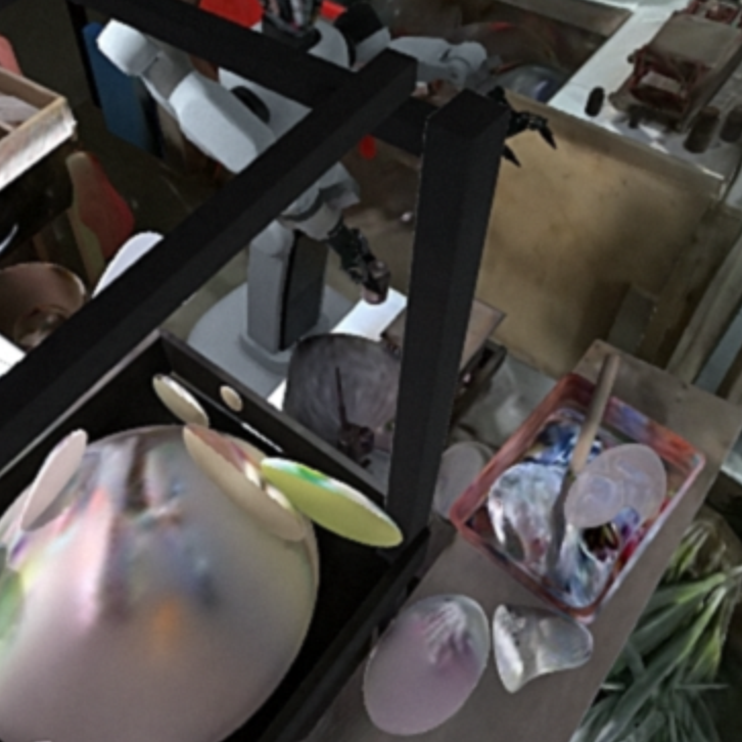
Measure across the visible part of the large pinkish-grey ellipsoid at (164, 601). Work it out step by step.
Actual span ≈ 41.5 cm
Edge pixels: (32, 483), (269, 695)
Apparent span = sqrt((269 - 32)^2 + (695 - 483)^2) = 318 px
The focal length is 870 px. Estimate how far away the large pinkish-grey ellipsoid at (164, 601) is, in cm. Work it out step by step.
Distance = focal length * actual span / apparent span = 870 * 41.5 / 318 = 113.5 cm
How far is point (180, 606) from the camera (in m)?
1.081
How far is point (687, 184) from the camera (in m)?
2.050
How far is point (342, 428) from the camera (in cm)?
151.7
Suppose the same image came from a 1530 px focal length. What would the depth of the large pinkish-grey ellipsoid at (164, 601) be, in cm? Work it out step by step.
Distance = focal length * actual span / apparent span = 1530 * 41.5 / 318 = 199.7 cm
